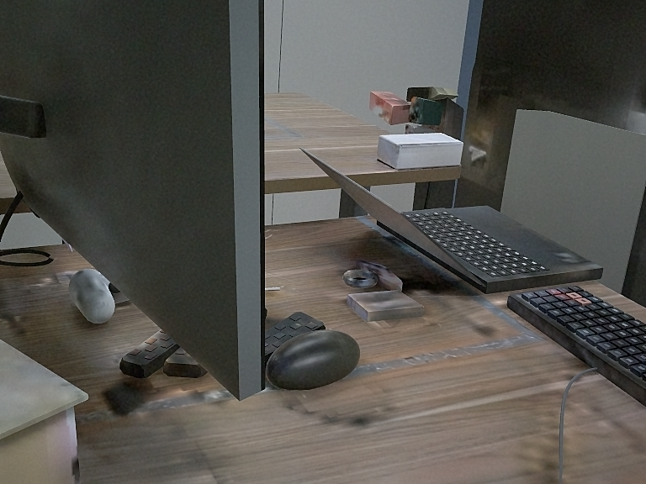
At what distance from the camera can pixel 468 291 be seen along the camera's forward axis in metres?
1.081

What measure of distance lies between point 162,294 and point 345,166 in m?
0.792

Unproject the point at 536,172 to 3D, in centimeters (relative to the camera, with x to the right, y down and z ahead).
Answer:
(78.6, -25.6, 289.6)

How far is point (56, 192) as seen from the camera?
0.776m

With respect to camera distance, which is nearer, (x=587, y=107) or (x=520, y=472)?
(x=520, y=472)

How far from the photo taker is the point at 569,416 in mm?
801

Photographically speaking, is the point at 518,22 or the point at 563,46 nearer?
the point at 563,46

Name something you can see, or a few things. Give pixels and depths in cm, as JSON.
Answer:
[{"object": "small rectangular block", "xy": [394, 307], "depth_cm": 98.0}, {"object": "black laptop", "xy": [463, 233], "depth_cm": 125.4}, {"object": "white box", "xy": [397, 148], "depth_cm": 136.8}, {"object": "black computer mouse", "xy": [320, 369], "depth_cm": 80.8}, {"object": "black keyboard", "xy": [588, 321], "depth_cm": 96.1}]

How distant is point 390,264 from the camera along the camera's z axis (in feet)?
3.791

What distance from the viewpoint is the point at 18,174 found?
907 mm

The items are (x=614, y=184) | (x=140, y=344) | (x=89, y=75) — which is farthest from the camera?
(x=614, y=184)

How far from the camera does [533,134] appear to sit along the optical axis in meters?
2.887

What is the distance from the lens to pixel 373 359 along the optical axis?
88.3cm

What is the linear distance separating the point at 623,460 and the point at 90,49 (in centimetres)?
59.2

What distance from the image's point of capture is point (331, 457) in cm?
70.7

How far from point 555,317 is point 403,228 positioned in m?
0.244

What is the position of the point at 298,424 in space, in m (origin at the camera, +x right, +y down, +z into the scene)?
(-0.024, 0.175, 0.751)

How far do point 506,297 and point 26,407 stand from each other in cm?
69.4
